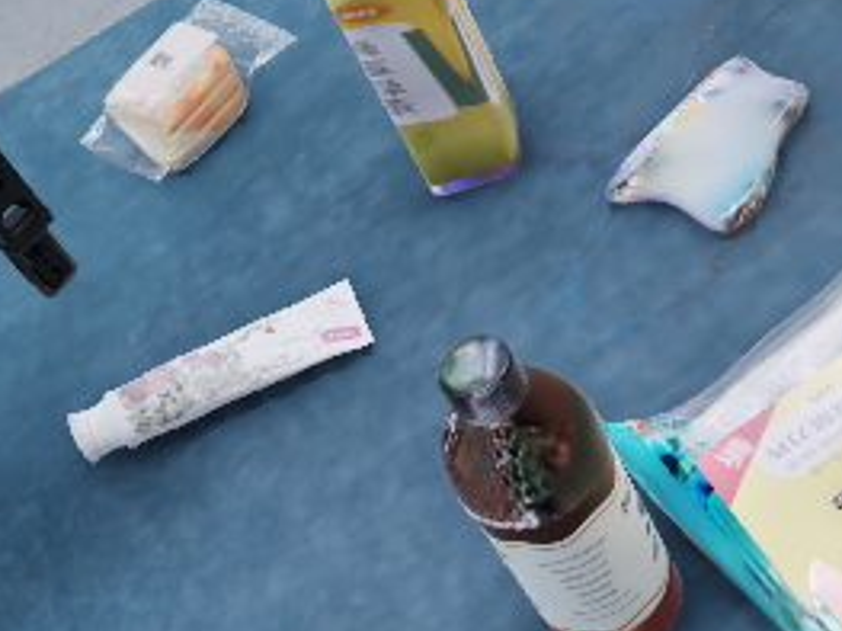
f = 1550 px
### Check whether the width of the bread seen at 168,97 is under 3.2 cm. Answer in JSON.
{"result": false}

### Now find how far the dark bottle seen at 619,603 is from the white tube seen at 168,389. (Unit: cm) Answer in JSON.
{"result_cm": 32.5}

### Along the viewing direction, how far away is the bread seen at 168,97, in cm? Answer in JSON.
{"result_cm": 100.0}

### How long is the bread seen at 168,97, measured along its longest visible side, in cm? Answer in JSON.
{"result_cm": 13.8}

